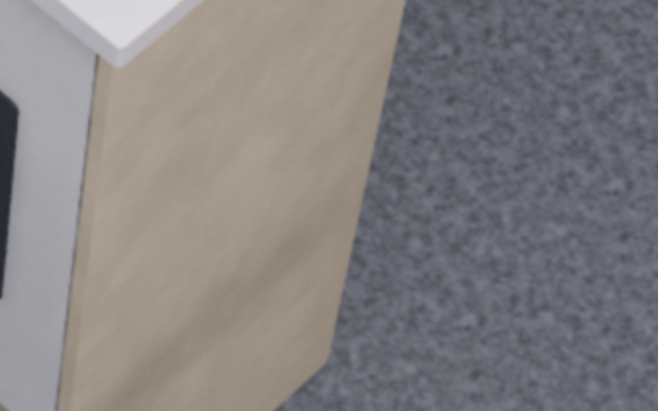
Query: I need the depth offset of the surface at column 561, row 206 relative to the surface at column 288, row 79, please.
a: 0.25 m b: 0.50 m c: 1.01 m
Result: b
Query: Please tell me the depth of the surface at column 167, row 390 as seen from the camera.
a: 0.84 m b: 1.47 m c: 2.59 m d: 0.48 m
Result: c
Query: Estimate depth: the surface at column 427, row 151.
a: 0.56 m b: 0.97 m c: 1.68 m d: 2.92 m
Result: d
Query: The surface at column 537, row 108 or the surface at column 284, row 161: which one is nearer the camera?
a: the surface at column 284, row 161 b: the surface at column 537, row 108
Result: a
